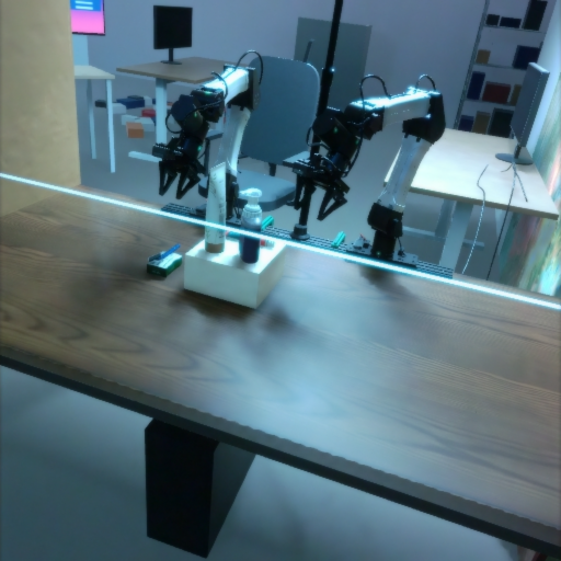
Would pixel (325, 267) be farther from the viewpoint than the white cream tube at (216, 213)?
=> Yes
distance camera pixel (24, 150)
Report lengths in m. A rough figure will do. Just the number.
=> 1.5
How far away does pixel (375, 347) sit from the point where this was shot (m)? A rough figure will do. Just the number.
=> 1.1
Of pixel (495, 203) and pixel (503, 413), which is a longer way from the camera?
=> pixel (495, 203)
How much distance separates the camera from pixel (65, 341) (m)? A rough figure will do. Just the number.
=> 1.0
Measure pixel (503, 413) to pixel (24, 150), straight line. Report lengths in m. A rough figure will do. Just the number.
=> 1.4
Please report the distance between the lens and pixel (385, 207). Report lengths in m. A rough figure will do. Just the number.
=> 1.4
